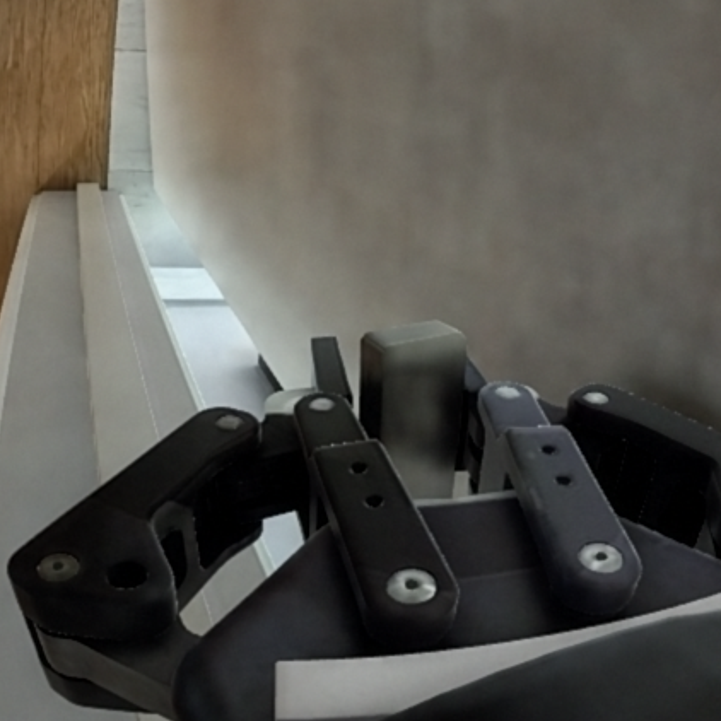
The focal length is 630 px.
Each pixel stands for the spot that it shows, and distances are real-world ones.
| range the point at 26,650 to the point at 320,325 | 22.2 cm |
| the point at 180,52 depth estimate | 59.7 cm |
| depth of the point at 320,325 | 34.6 cm |
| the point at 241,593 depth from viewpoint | 26.6 cm |
